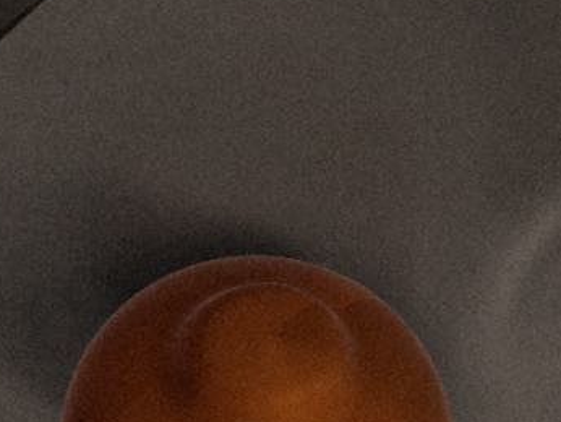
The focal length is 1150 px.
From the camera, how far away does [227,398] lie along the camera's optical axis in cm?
7.9

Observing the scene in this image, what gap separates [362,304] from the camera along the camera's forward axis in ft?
0.30

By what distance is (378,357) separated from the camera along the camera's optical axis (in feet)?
0.28

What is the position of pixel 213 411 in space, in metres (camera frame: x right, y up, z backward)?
(-0.005, -0.014, -0.080)

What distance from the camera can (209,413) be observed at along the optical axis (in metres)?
0.08

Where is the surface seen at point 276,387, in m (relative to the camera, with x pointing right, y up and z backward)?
(0.000, -0.012, -0.079)

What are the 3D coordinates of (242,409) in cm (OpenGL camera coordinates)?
(-0.3, -1.4, -7.9)

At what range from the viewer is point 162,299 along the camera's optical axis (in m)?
0.09

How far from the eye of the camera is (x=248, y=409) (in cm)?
7.9

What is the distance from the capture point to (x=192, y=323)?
0.08 metres

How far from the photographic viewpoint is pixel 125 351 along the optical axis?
0.09 m

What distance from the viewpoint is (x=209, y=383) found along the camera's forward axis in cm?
8.0
